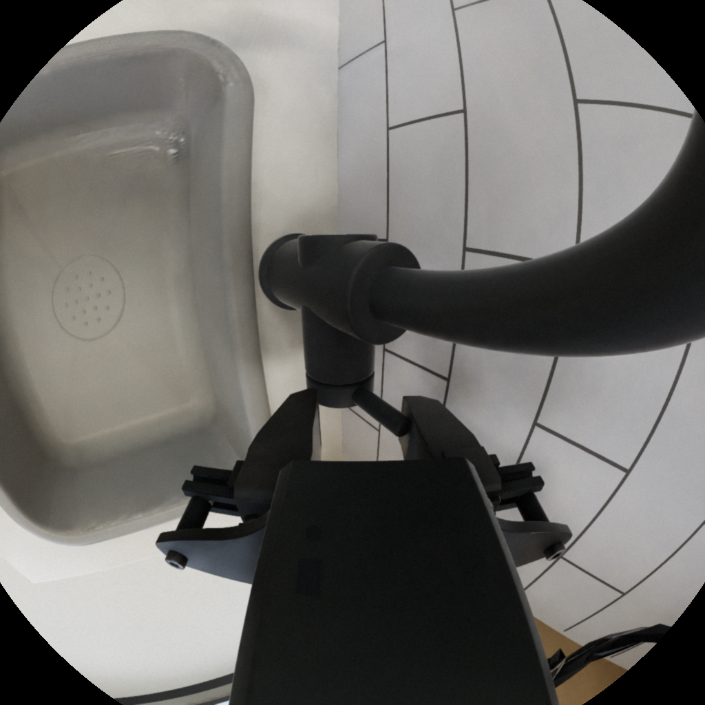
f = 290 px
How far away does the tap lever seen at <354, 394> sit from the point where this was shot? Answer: It's 10.9 centimetres away.
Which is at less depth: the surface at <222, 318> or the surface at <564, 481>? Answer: the surface at <564, 481>
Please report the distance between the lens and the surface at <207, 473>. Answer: 6.9 centimetres from the camera.
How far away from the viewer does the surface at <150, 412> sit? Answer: It's 16.2 centimetres away.
